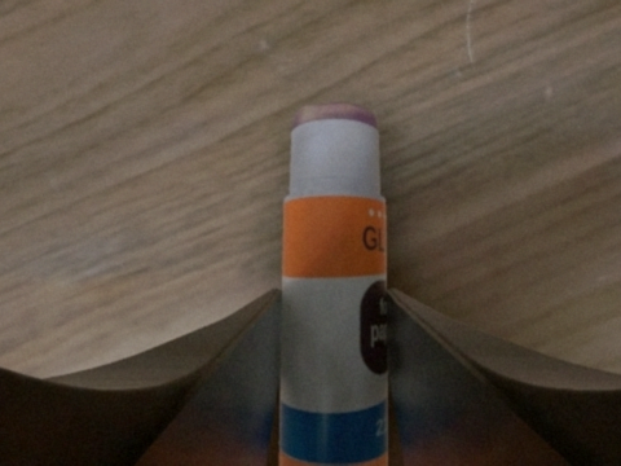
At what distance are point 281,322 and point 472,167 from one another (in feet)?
0.252

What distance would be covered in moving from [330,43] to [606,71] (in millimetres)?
90

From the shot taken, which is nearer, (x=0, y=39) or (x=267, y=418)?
(x=267, y=418)

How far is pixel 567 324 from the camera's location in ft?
0.438

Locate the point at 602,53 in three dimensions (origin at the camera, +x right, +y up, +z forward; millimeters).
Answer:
(96, 59, 144)

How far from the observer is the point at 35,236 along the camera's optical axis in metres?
0.138

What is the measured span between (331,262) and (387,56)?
77 mm

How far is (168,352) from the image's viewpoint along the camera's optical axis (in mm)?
61

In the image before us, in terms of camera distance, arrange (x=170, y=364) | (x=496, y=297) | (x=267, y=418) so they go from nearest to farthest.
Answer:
(x=170, y=364), (x=267, y=418), (x=496, y=297)

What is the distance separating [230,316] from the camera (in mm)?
84

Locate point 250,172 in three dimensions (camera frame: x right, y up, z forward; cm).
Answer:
(-1.9, 1.9, 14.0)

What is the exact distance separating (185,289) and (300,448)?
5.8cm

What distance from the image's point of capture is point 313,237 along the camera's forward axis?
108 mm

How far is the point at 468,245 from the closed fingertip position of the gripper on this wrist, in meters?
0.048

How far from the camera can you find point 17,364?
0.437 ft

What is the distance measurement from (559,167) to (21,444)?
15.2cm

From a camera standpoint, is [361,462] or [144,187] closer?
[361,462]

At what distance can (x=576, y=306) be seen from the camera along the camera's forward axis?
5.28 inches

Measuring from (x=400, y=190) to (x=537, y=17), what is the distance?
0.246 feet

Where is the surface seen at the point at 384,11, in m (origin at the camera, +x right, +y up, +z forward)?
(0.024, 0.073, 0.146)

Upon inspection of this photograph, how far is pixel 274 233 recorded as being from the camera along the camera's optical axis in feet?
0.451

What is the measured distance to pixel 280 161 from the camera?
0.460 feet

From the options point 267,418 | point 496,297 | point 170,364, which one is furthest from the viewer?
point 496,297

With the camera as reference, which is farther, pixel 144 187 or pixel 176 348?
pixel 144 187

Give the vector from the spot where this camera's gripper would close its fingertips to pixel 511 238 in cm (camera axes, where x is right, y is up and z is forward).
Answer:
(5.7, 1.7, 1.5)

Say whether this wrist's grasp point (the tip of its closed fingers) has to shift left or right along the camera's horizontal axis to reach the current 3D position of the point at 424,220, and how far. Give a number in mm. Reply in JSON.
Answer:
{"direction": "right", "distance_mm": 30}

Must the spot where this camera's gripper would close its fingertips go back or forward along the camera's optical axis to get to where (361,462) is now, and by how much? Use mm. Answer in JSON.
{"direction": "back", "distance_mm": 20}
